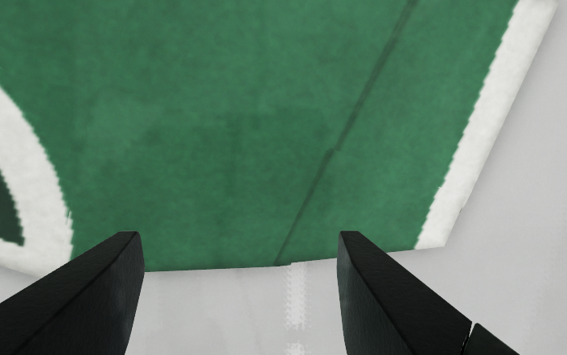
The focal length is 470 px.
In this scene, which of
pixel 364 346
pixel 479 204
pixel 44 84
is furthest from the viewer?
pixel 479 204

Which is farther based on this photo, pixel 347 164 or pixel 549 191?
pixel 549 191

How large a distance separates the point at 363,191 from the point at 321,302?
0.182 feet

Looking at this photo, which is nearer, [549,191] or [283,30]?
[283,30]

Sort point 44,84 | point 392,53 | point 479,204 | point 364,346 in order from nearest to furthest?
point 364,346 → point 44,84 → point 392,53 → point 479,204

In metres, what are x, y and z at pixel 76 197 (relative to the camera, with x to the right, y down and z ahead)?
(-0.063, 0.006, 0.140)

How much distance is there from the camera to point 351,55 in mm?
142

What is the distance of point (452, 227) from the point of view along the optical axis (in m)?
0.184

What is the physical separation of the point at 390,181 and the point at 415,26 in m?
0.053

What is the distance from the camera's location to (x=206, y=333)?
0.608 ft

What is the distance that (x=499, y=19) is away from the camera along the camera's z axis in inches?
5.84

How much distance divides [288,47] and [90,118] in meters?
0.060

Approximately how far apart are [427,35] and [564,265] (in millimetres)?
143

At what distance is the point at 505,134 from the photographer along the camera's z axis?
17.7cm

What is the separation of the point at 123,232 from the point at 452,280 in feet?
0.532

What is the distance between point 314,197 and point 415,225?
0.045m

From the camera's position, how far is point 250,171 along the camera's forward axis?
15.1 cm

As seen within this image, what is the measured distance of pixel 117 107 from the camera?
0.431ft

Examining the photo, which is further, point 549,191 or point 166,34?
point 549,191

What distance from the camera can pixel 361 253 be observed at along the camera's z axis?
3.08 inches

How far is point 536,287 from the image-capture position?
0.732ft

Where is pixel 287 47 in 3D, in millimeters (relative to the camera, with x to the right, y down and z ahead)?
(1, -38, 136)

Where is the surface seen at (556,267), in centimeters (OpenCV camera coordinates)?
(12.7, 4.2, 22.0)
